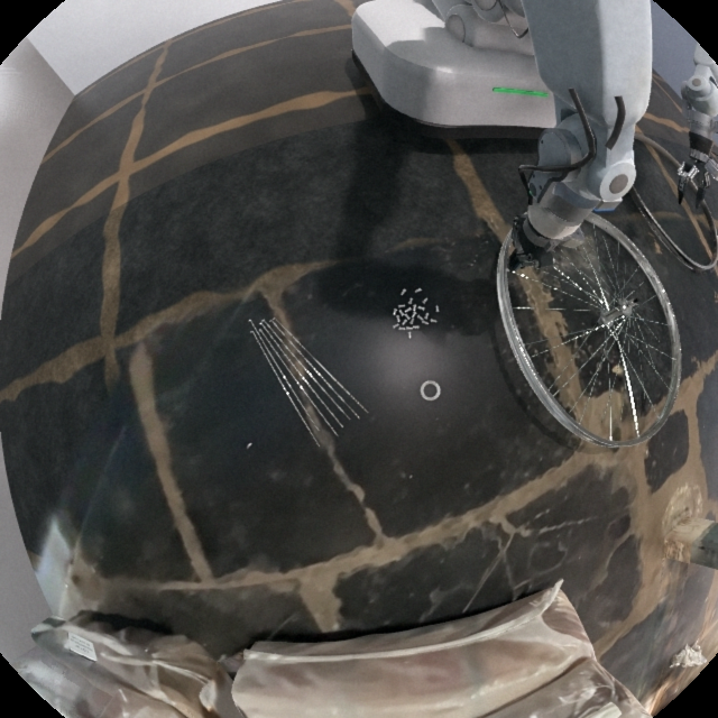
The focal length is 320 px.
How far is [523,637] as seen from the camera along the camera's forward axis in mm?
376

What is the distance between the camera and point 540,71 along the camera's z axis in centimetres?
17.2

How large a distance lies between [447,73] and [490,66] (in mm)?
111

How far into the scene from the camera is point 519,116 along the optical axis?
55.7 centimetres

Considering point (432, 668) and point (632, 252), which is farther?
point (632, 252)

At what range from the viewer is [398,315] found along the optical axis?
2.059 ft

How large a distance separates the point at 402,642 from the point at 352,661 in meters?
0.11

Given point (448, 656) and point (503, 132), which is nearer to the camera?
point (448, 656)

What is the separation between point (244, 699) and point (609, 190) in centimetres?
87.9

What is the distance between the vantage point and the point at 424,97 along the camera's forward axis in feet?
1.72

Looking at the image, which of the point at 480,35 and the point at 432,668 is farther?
the point at 480,35

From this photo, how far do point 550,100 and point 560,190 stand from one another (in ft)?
1.77

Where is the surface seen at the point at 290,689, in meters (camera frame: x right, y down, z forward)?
(-0.119, 0.572, 0.331)

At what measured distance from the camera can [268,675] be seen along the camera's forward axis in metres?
0.37

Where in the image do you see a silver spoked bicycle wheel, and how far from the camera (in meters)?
[540, 390], 0.519 meters

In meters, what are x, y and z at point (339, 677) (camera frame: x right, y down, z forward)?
(-0.035, 0.567, 0.367)

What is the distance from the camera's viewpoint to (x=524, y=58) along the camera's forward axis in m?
0.44

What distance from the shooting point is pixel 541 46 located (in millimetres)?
142
